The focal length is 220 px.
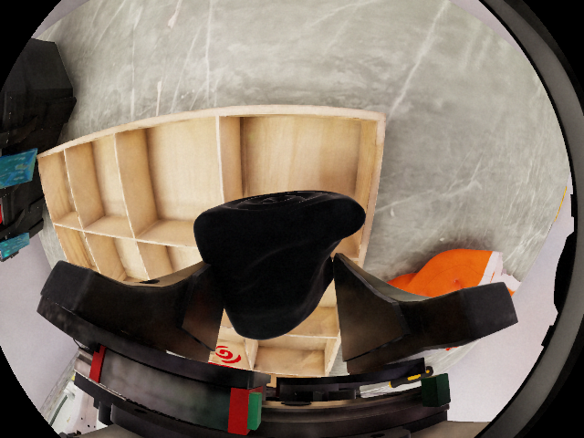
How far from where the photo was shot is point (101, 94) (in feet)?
0.550

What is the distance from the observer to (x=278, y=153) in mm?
187

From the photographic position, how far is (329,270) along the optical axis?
0.529ft

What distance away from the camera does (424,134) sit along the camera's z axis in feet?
0.556

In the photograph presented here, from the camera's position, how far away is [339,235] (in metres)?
0.103

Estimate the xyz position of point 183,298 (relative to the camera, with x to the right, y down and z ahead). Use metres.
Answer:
(-0.046, 0.034, 0.081)

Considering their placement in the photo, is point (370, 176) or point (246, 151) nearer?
point (370, 176)

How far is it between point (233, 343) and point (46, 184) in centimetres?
40.2

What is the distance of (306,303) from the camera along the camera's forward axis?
137mm

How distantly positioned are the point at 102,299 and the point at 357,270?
10.8 centimetres

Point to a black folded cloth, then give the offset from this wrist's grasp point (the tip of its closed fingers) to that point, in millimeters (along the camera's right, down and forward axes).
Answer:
(275,232), offset (-1, -14, -49)

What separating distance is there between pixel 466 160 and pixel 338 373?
0.414m

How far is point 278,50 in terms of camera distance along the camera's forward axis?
0.496 ft

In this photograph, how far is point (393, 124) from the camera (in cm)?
17.0

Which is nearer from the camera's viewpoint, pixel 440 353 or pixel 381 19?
pixel 381 19

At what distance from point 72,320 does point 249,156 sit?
0.598 ft

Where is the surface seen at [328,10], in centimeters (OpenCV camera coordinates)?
(3.2, -18.4, 13.0)
